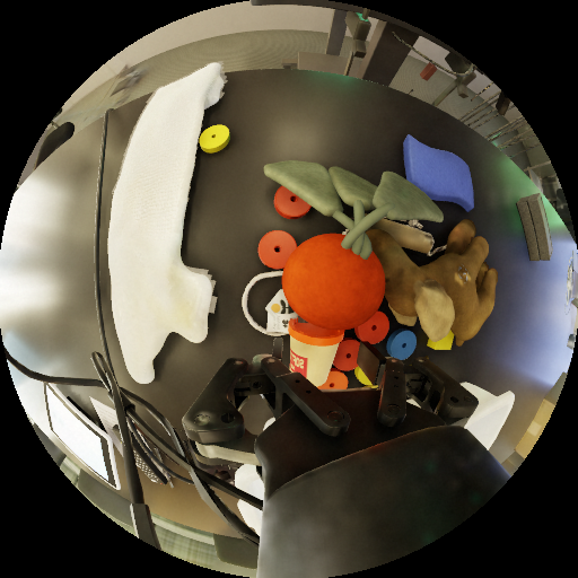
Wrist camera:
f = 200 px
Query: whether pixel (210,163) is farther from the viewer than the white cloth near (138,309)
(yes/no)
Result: yes
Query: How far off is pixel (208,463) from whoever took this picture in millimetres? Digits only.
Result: 57
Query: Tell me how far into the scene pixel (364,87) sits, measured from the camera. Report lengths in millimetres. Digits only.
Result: 164
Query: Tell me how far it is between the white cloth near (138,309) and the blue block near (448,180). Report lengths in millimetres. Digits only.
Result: 364
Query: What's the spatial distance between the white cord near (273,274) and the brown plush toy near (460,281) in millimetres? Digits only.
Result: 182
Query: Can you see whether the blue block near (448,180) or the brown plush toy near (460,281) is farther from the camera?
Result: blue block
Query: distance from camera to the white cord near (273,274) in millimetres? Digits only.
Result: 186
